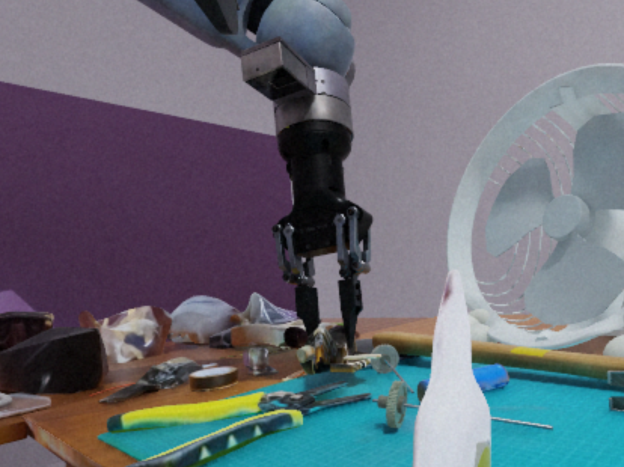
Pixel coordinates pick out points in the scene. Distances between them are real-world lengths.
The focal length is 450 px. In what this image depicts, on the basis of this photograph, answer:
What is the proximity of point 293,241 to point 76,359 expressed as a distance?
0.289 m

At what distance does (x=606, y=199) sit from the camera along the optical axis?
382 millimetres

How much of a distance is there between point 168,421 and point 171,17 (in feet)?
1.205

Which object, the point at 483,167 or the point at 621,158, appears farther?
the point at 483,167

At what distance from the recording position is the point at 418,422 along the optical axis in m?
0.122

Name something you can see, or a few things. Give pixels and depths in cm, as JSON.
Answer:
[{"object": "yellow wire stripper", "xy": [291, 405], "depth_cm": 29.5}]

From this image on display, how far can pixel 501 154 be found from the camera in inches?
19.68

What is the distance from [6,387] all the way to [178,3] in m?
0.473

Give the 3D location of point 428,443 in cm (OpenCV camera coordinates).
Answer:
(3.2, 5.8, 11.6)

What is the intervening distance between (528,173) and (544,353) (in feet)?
0.798

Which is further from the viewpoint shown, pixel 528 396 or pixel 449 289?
pixel 528 396

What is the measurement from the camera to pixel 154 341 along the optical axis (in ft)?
2.570

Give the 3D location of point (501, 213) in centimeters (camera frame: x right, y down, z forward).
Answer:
(21.5, -2.3, 49.4)

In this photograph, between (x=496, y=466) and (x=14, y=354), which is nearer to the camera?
(x=496, y=466)

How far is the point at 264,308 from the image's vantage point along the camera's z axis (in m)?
0.713

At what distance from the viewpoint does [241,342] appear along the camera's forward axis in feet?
2.323

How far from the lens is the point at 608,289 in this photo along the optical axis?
13.72 inches

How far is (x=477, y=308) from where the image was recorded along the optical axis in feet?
1.526
